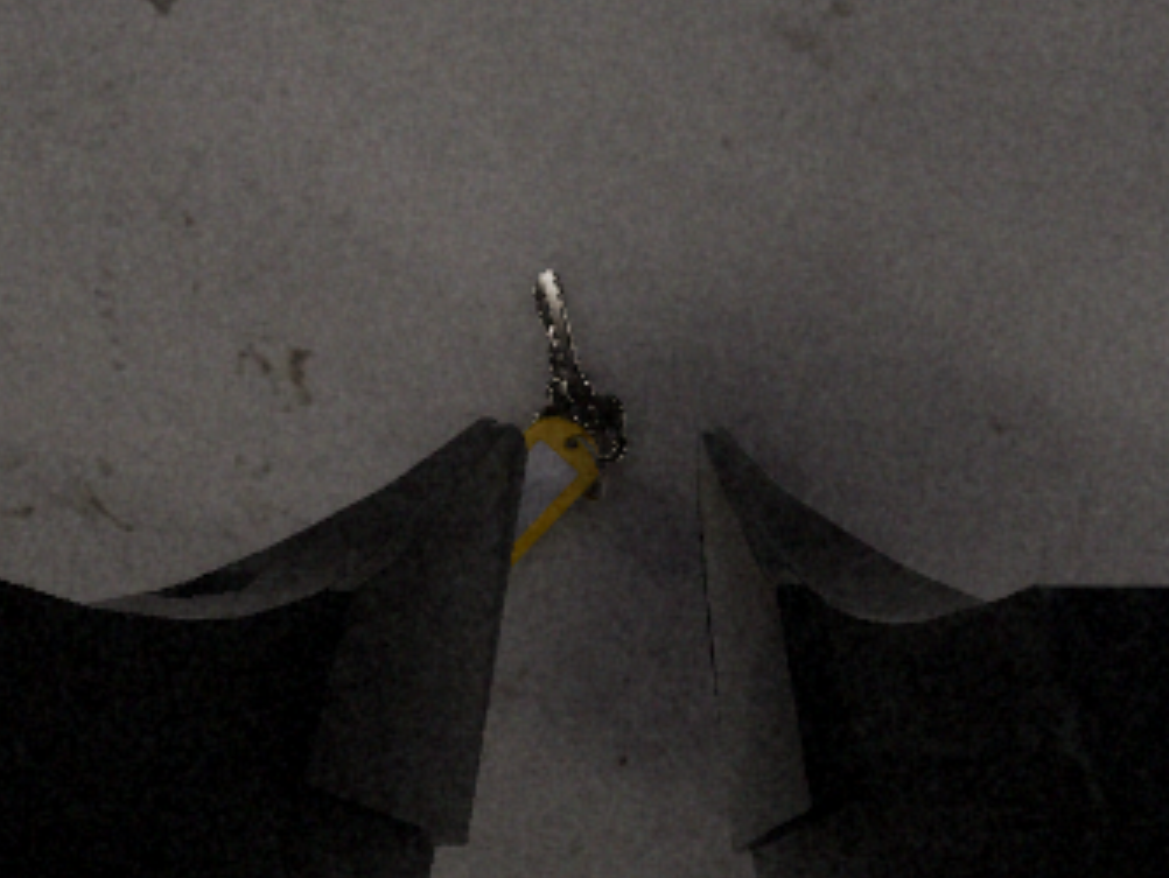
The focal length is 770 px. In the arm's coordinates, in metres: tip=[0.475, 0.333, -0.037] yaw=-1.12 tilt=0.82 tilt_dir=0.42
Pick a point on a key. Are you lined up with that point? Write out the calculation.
Key: pixel (554, 456)
Spot straight below the gripper: (609, 381)
Gap right in the image ≈ -0.015 m
Gap up in the image ≈ -0.019 m
Image right, in the arm's axes = (cos(yaw), sin(yaw)) = (cos(-1.12), sin(-1.12)) = (0.436, -0.900)
Image up, in the arm's axes = (-sin(yaw), cos(yaw)) = (0.900, 0.436)
Move = gap right × image right + gap up × image up = -0.015 × (0.436, -0.900) + (-0.019) × (0.900, 0.436) = (-0.024, 0.005) m
New position = tip + move = (0.475, 0.333) + (-0.024, 0.005) = (0.451, 0.338) m
Length of the move = √((-0.024)² + 0.005²) = 0.025 m
Lined up (within 0.02 m)? 0.025 ≥ 0.02, so no
